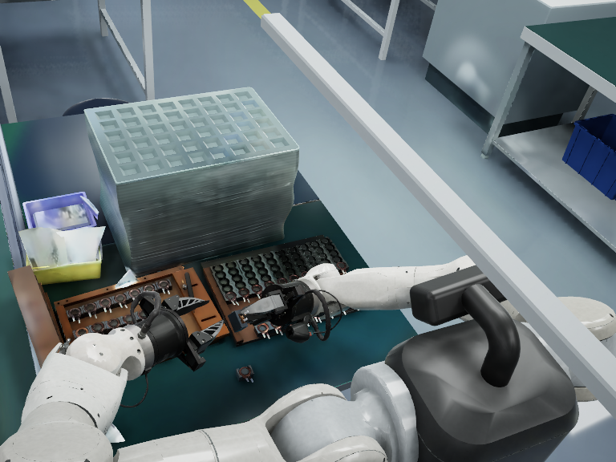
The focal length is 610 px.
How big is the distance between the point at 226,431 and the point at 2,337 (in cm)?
83.8

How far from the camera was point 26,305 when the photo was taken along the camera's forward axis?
1.215m

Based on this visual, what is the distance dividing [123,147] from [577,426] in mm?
1830

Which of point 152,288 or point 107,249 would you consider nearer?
point 152,288

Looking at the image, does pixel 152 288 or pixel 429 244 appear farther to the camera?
pixel 429 244

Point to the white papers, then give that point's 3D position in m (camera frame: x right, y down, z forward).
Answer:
(35,245), at (-0.610, 0.033, 1.355)

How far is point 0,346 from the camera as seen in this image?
123.5 centimetres

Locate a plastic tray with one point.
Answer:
[237, 128]

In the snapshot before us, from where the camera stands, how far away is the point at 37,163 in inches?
65.91

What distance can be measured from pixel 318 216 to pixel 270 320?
560 millimetres

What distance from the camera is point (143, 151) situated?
132.3cm

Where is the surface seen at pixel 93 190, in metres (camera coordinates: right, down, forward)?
(-0.575, -0.109, 1.622)

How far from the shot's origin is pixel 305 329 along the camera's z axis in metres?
1.146

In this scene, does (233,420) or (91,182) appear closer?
(233,420)

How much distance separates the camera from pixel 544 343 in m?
0.769

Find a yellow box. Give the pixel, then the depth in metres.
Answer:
(95,272), 1.383 metres

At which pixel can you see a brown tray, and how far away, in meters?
(247,338), 1.321 meters

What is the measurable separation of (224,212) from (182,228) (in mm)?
106

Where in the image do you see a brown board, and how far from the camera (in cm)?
(42, 347), 114.9 cm

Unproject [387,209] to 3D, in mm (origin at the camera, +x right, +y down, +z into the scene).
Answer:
(386, -103, 2925)

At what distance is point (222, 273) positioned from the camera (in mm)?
1442

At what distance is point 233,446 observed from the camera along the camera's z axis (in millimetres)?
601
